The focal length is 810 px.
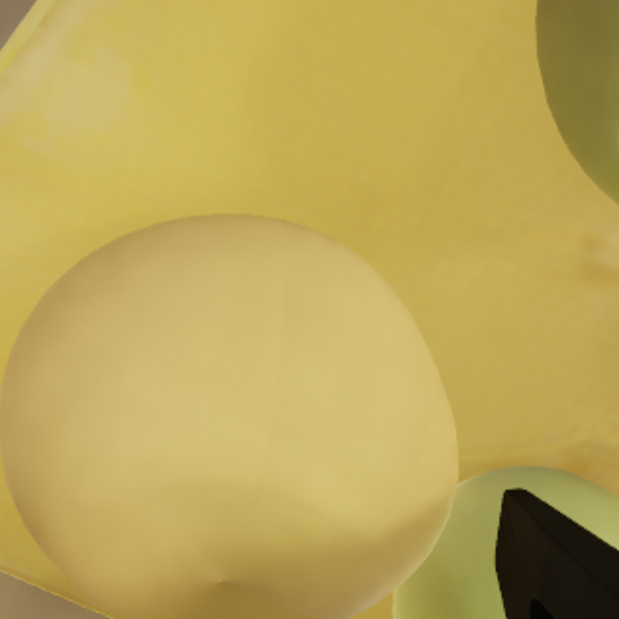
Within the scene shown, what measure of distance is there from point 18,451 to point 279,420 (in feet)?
0.11

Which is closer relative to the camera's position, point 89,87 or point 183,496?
point 183,496

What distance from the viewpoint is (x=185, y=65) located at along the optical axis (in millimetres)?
116

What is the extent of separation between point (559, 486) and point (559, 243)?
0.165 feet

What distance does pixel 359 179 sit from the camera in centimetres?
12.9

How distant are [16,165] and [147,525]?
0.204 feet

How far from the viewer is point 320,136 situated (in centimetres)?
12.4

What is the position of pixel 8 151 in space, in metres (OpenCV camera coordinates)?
(-0.046, -0.024, 0.124)

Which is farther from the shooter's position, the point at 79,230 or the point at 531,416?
the point at 531,416

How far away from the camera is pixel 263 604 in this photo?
0.11 m

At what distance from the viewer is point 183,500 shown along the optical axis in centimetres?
9.3

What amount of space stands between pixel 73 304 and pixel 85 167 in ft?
0.11

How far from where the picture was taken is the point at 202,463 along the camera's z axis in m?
0.09

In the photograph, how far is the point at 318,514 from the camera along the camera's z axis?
96 millimetres

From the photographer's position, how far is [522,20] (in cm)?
11.4

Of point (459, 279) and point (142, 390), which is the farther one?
point (459, 279)

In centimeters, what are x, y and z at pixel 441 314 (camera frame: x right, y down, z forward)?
(2.4, 0.1, 14.6)

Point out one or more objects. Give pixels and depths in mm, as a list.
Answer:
- pale tan ball [216,459]: 90 mm
